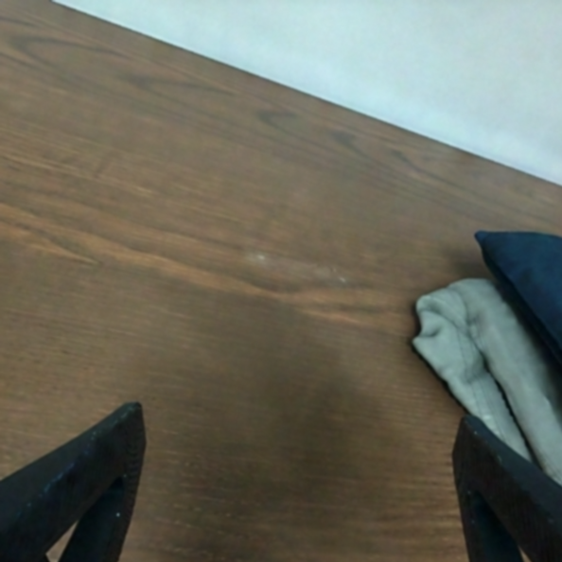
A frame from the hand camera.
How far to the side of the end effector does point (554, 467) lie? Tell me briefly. 15.3 centimetres to the right.
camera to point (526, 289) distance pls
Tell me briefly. Maybe 28.2 centimetres.
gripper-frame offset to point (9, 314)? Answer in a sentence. You'd move 17.5 centimetres to the left, 4.9 centimetres down and 12.6 centimetres forward.
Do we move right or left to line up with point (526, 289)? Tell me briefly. Looks like right.
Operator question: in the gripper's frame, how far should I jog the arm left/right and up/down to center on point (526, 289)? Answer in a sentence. To line the gripper up with point (526, 289) in its own frame, it should move 14.6 centimetres to the right and 5.7 centimetres down.
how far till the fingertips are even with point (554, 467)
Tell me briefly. 10.9 centimetres or so.
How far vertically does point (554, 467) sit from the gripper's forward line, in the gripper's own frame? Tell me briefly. 14.1 centimetres down in the tool frame.
